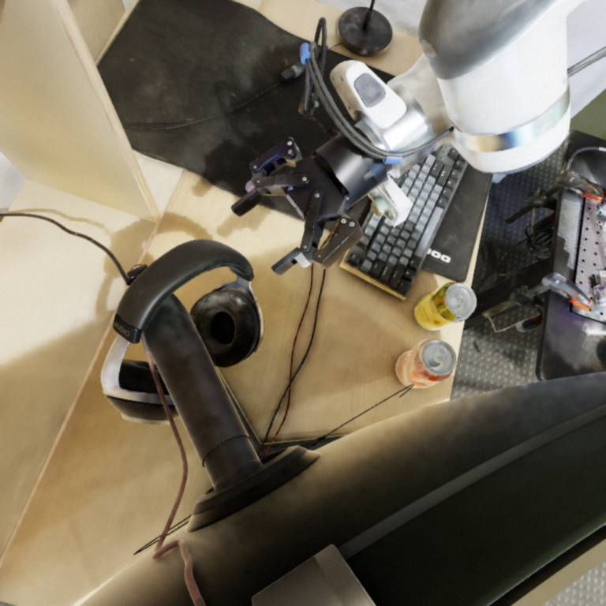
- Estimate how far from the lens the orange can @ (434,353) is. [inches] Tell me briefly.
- 24.6 inches or so.
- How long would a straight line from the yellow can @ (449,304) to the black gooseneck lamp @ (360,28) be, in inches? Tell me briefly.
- Somewhere around 25.6 inches.
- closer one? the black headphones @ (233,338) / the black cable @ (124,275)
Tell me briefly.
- Closer: the black cable
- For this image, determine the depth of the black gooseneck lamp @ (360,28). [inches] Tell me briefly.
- Approximately 35.3 inches.
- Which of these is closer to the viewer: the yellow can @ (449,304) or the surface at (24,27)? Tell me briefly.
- Looks like the surface at (24,27).
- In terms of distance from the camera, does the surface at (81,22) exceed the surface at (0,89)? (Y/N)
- Y
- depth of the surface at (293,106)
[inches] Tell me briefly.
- About 33.1 inches from the camera.
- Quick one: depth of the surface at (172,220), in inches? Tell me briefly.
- The depth is 29.4 inches.
